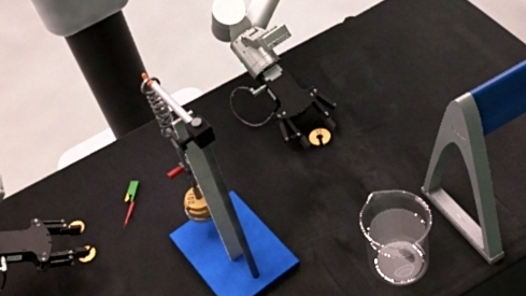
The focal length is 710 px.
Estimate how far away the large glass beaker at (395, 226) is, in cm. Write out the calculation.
True span ≈ 13.5 cm
Endpoints: (395, 190), (395, 285)
Span in pixels = 285 − 190 = 95 px
Distance = focal length × true span ÷ span in pixels = 710 × 13.5 ÷ 95 = 100.9 cm
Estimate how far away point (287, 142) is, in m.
1.219
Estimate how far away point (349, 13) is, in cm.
252.2
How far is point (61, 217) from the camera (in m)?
1.224
